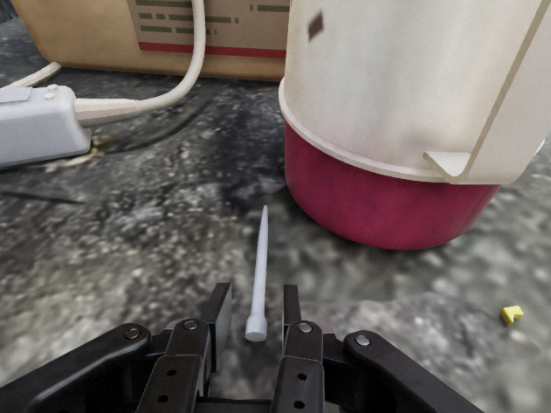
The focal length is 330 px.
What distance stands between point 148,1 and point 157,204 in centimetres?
19.9

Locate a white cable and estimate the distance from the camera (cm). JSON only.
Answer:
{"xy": [17, 123], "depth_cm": 22.4}

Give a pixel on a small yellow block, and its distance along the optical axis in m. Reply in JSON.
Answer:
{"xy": [509, 311], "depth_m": 0.165}

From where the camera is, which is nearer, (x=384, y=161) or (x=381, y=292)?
(x=384, y=161)

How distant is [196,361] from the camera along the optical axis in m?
0.088

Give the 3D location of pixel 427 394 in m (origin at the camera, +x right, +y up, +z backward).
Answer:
(0.039, -0.048, -0.085)

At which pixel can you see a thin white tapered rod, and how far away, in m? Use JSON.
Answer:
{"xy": [257, 311], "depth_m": 0.160}

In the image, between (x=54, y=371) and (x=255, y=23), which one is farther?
(x=255, y=23)

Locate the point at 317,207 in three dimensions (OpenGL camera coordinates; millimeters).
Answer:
(25, -1, -200)

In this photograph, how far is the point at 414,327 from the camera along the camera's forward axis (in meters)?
0.164

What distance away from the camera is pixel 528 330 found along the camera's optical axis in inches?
6.46

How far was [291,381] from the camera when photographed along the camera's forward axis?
81 mm

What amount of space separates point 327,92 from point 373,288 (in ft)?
0.344

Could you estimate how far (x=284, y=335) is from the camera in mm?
122

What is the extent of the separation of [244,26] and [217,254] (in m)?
0.219

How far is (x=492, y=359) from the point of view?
6.07 inches

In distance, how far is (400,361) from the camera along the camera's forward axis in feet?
0.319

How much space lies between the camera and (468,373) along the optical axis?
15.0 cm

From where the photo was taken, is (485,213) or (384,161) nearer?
(384,161)

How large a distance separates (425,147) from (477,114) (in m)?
0.022
